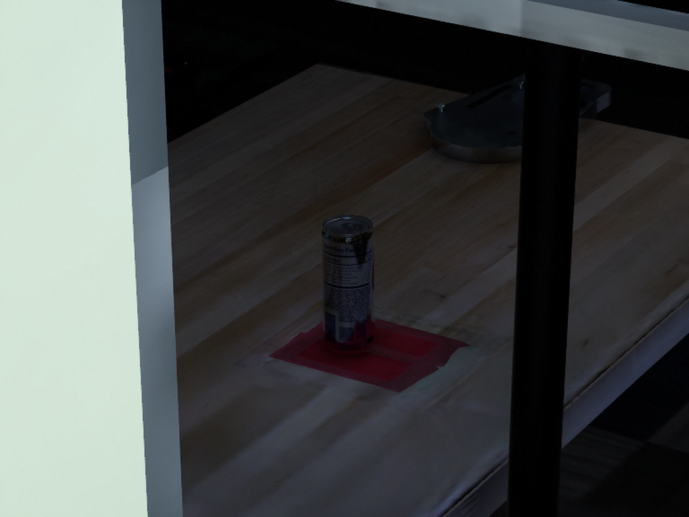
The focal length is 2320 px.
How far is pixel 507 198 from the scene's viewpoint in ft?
8.987

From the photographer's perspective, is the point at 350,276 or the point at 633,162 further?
the point at 633,162

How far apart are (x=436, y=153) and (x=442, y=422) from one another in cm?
69.7

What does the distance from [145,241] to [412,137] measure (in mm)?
1687

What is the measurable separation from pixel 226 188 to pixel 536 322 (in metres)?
1.278

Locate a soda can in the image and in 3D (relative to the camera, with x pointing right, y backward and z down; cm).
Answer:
(349,246), at (0.5, -230.8, -1.2)

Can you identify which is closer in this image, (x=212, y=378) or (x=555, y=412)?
(x=555, y=412)

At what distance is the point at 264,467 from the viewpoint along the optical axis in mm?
2160

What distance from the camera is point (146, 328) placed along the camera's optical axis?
50.08 inches

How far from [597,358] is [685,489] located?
1.272 m

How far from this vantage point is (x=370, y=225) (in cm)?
233.3

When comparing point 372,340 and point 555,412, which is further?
point 372,340

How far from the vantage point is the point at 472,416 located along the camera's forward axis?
2.247 metres

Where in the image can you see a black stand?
[545,276]

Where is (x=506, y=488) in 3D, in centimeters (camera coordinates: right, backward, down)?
(15.2, -217.6, 21.6)

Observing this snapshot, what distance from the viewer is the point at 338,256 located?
2314mm

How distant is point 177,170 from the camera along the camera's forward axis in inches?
111.50

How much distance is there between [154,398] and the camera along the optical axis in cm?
129.4

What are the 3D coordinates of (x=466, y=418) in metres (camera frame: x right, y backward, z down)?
(0.117, -2.243, 0.155)
